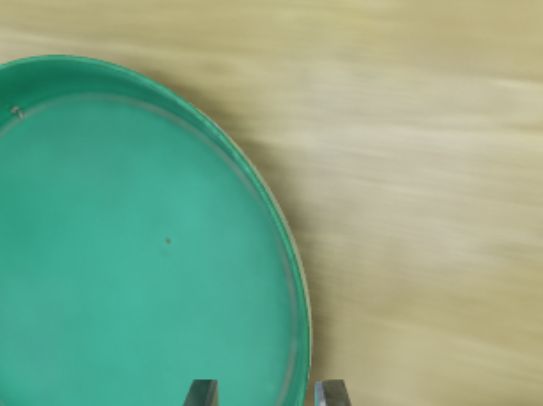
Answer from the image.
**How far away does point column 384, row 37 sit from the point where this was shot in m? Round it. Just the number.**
0.17

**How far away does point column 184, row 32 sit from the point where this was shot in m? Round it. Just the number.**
0.20

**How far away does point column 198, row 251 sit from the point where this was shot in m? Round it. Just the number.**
0.20

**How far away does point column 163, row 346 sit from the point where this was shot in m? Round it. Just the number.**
0.21

